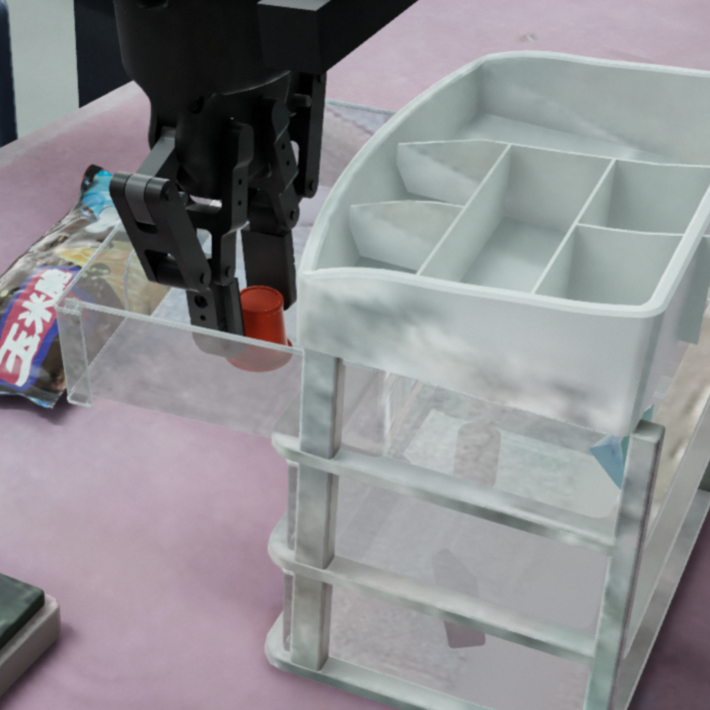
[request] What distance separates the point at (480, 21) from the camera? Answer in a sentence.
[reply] Along the camera's viewing axis, the point at (480, 21) is 56.8 inches out.
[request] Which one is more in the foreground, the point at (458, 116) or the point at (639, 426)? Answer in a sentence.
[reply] Of the point at (458, 116) and the point at (639, 426), the one in front from the camera's view is the point at (639, 426).
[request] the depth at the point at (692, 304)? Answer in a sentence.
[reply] The estimated depth of the point at (692, 304) from the camera is 30.6 inches.
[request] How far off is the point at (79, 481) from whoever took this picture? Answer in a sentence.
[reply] The point at (79, 481) appears at a camera distance of 39.1 inches.
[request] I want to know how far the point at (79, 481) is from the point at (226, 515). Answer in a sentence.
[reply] Between the point at (79, 481) and the point at (226, 515), the distance is 3.1 inches.
